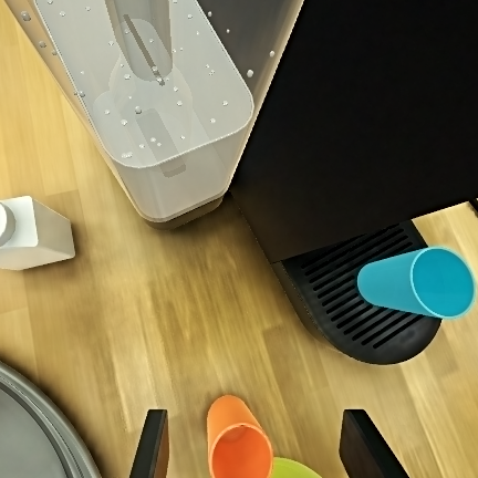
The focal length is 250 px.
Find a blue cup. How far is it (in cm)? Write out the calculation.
Pixel: (403, 274)
Edge pixels: (416, 250), (416, 313)
Size in the image = 313 − 250 = 63 px
Physical size ≈ 3.7 cm
Distance from the camera = focal length × physical size / size in the image = 250 × 3.7 / 63 = 14.7 cm
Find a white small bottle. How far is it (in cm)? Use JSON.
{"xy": [33, 249], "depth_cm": 15.8}
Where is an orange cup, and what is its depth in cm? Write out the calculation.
Pixel: (253, 455)
Edge pixels: (208, 436), (267, 436)
Size in the image = 267 − 208 = 59 px
Physical size ≈ 3.6 cm
Distance from the camera = focal length × physical size / size in the image = 250 × 3.6 / 59 = 15.3 cm
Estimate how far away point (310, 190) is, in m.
0.121
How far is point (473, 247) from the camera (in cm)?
24.6
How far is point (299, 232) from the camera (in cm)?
14.8
